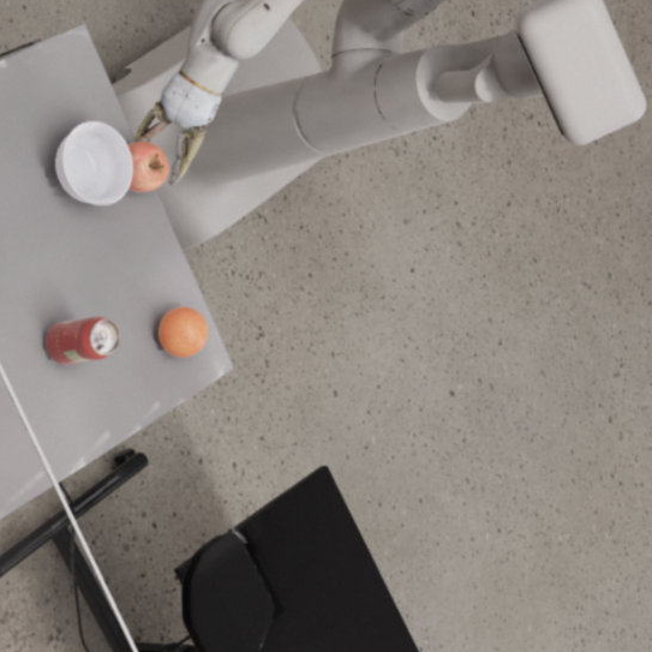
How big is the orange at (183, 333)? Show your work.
Physical size ≈ 7.9 cm
Edge pixels: (183, 307), (183, 357)
Apparent size = 357 − 307 = 50 px
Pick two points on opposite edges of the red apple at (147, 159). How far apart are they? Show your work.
Physical size ≈ 7.4 cm
Edge pixels: (147, 143), (149, 190)
Apparent size = √((149 − 147)² + (190 − 143)²) = 47 px
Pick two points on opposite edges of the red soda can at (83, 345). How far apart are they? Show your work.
Physical size ≈ 6.3 cm
Edge pixels: (79, 319), (86, 361)
Apparent size = √((86 − 79)² + (361 − 319)²) = 43 px
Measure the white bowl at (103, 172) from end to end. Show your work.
Physical size ≈ 13.0 cm
Edge pixels: (94, 121), (94, 205)
Apparent size = 205 − 121 = 84 px
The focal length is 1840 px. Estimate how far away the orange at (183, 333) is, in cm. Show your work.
Distance from the camera = focal length × physical size / apparent size = 1840 × 7.9 / 50 = 290.7 cm
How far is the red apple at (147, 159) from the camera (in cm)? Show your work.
Distance from the camera = focal length × physical size / apparent size = 1840 × 7.4 / 47 = 289.7 cm
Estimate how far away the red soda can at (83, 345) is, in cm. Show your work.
Distance from the camera = focal length × physical size / apparent size = 1840 × 6.3 / 43 = 269.6 cm
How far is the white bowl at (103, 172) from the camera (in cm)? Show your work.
Distance from the camera = focal length × physical size / apparent size = 1840 × 13.0 / 84 = 284.8 cm
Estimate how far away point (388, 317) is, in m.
4.461
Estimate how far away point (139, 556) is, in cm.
393.7
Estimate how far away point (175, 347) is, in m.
2.867
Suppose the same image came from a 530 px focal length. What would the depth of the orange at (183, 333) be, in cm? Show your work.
Distance from the camera = focal length × physical size / apparent size = 530 × 7.9 / 50 = 83.7 cm
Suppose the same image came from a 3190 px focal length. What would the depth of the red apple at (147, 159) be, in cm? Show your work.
Distance from the camera = focal length × physical size / apparent size = 3190 × 7.4 / 47 = 502.3 cm
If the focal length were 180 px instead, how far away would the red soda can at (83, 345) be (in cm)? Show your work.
Distance from the camera = focal length × physical size / apparent size = 180 × 6.3 / 43 = 26.4 cm
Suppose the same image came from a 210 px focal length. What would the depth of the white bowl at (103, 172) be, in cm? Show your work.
Distance from the camera = focal length × physical size / apparent size = 210 × 13.0 / 84 = 32.5 cm
